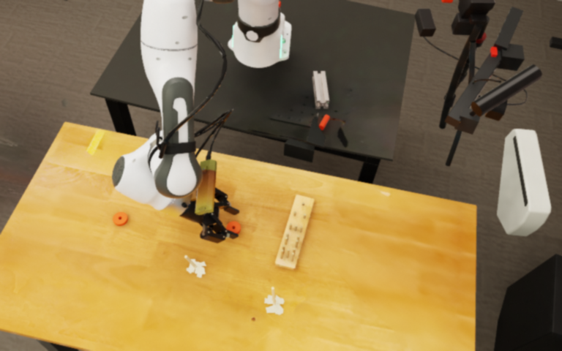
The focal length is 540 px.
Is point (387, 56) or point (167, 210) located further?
point (387, 56)

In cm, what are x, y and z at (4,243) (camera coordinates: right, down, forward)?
(-69.2, 17.1, 134.0)

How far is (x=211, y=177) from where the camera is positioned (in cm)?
123.3

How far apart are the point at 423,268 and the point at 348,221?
223mm

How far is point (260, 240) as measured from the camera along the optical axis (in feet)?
4.52

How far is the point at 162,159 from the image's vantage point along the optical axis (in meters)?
1.09

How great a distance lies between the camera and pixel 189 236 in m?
1.37

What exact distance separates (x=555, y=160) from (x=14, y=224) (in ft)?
7.20

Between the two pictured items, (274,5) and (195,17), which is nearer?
(195,17)

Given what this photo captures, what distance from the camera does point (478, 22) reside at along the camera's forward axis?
4.341 feet

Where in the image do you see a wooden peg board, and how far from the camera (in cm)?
(288, 248), 130.7 cm

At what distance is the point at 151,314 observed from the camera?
1257 millimetres

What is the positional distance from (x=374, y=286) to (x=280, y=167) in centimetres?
42.0

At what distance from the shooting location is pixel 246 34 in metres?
1.48

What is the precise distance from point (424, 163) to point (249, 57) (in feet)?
3.75

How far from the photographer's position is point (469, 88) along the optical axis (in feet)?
3.89

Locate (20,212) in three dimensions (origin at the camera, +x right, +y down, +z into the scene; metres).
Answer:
(-0.678, 0.096, 1.391)

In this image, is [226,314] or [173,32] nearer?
[173,32]
